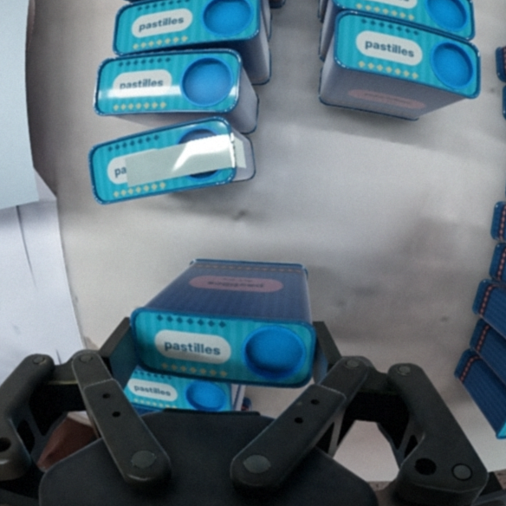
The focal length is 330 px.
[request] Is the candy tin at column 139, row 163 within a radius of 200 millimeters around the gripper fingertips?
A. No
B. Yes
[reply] B
